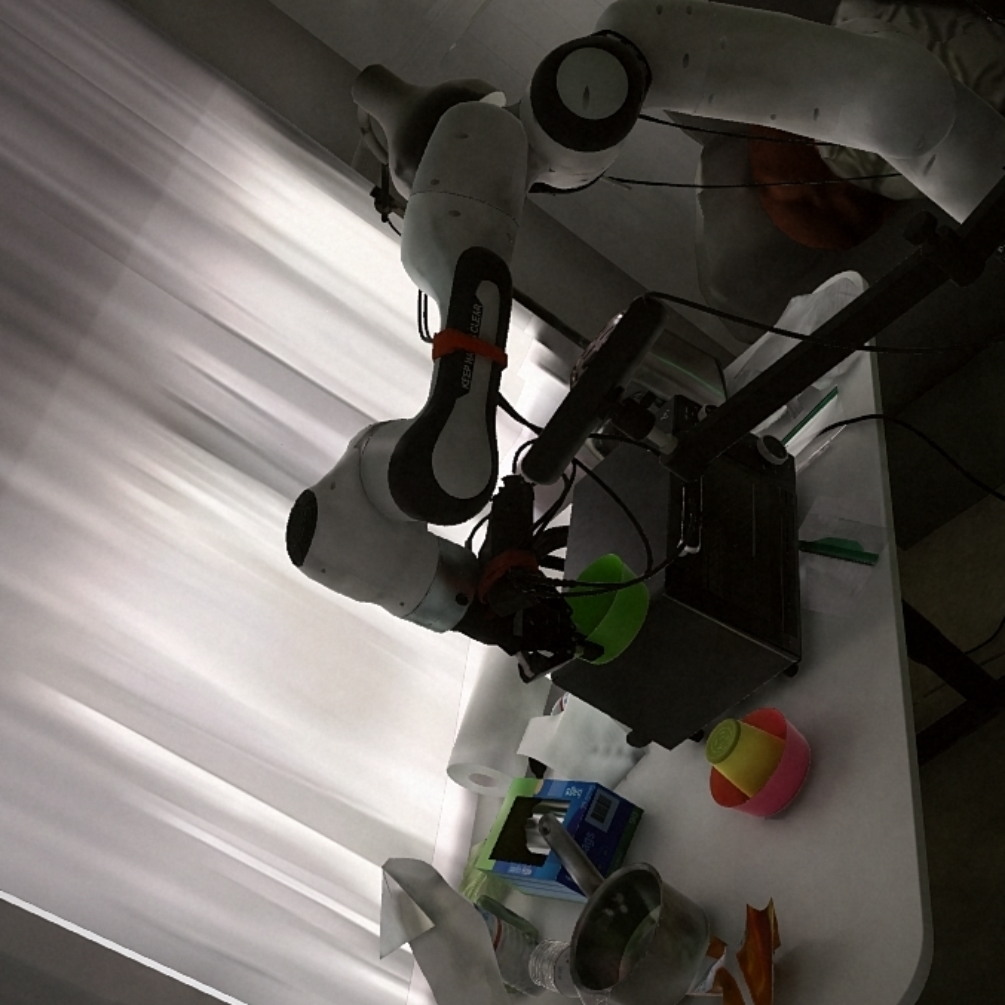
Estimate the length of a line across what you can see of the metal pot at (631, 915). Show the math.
Actual size: about 14.3 cm
Opposite edges: (573, 982), (635, 862)
Apparent size = sqrt((635 - 573)^2 + (982 - 862)^2) = 135 px
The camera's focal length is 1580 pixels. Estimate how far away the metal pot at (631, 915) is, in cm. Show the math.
Depth = focal length * actual size / apparent size = 1580 * 14.3 / 135 = 167.4 cm
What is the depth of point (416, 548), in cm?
148.4
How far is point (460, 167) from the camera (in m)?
1.488
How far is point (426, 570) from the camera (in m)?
1.484
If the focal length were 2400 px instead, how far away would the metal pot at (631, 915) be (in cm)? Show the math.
Depth = focal length * actual size / apparent size = 2400 * 14.3 / 135 = 254.2 cm
